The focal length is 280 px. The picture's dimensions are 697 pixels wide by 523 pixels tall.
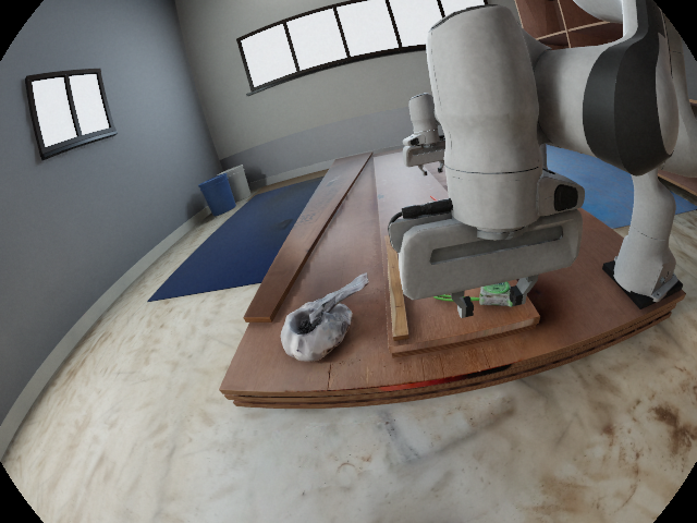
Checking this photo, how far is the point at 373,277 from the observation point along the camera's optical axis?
764mm

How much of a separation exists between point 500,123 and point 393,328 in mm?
416

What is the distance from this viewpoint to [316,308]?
61.9 cm

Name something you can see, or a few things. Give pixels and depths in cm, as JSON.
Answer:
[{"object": "brown wooden board", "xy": [310, 219], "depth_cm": 125.2}, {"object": "white plastic bag", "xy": [308, 341], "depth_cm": 53.5}]

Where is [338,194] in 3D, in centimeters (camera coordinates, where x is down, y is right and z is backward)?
(-37.2, -5.7, -150.5)

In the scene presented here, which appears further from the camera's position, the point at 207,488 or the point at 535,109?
the point at 207,488

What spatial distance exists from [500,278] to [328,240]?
2.766ft

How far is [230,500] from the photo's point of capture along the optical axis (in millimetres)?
369

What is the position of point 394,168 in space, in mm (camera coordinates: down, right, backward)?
(-586, 291, -1659)

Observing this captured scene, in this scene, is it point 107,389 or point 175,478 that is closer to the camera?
point 175,478

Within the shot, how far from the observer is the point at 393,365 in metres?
0.495

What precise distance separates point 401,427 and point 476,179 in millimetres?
472

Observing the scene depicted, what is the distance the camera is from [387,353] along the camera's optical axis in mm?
525

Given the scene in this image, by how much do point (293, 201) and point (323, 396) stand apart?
1.779 m

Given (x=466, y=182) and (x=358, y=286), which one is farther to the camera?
(x=358, y=286)

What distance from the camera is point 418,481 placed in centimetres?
35.8

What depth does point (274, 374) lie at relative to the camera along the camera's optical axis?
0.541 m

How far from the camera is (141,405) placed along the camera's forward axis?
61.3 cm
